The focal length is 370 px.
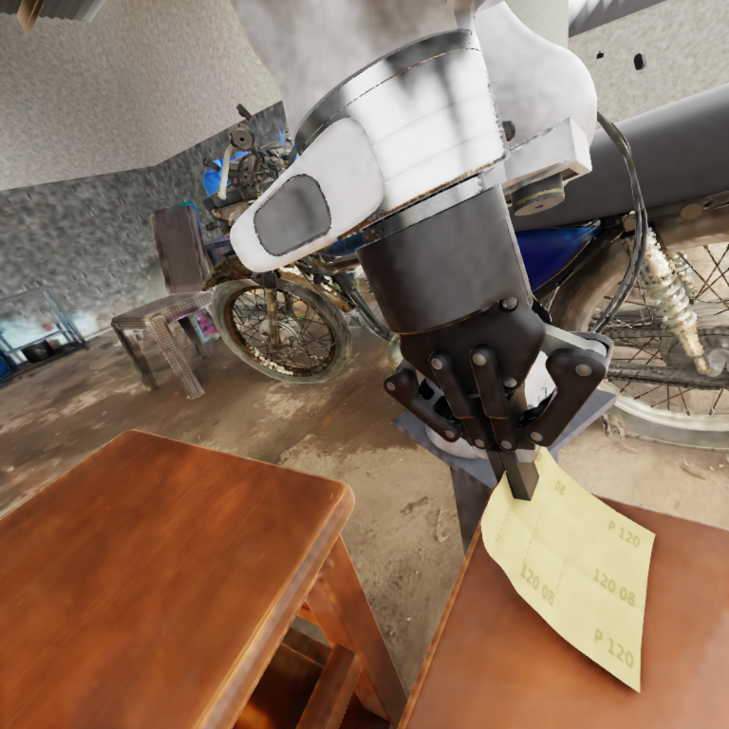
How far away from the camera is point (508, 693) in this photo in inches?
7.73

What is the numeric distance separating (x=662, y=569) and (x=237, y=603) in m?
0.294

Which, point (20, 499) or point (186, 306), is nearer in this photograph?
point (20, 499)

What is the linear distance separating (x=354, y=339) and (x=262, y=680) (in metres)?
1.463

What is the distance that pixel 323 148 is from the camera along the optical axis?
0.136m

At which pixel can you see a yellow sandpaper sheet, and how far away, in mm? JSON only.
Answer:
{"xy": [596, 574], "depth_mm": 224}

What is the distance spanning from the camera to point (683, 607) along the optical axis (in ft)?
0.694

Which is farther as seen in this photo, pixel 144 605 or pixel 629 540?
pixel 144 605

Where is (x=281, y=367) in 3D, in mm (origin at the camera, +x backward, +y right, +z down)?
(-1585, -361, 14)

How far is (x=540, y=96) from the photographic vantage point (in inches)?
9.63

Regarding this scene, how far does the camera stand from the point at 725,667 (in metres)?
0.186

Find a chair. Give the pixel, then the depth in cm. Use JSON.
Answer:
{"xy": [186, 250], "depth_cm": 183.6}

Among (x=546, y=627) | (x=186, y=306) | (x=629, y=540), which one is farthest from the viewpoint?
(x=186, y=306)

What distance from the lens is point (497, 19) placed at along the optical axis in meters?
0.254

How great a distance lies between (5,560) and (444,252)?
522 mm

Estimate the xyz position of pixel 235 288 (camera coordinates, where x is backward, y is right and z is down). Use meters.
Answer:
(-1.285, -0.453, -0.269)

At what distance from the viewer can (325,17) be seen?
0.125m

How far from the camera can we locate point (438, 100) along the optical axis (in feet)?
0.424

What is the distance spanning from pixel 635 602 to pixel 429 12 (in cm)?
30.8
